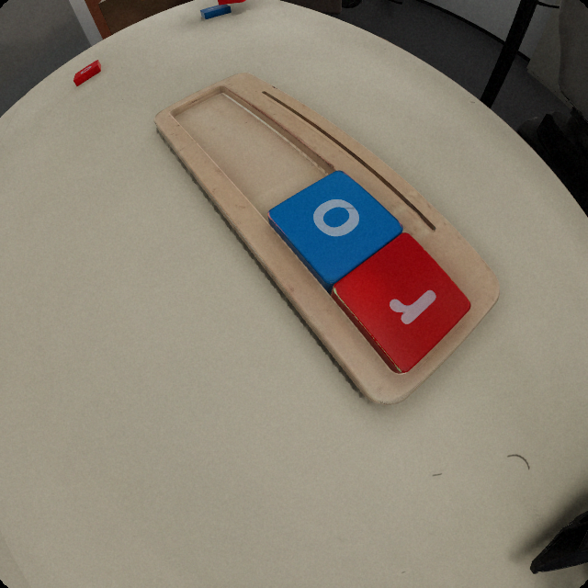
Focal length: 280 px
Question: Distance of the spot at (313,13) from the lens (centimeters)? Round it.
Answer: 19

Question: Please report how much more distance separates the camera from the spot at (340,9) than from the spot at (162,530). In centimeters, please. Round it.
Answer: 62

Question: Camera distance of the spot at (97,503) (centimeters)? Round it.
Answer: 7

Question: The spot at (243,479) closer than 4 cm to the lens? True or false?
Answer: False

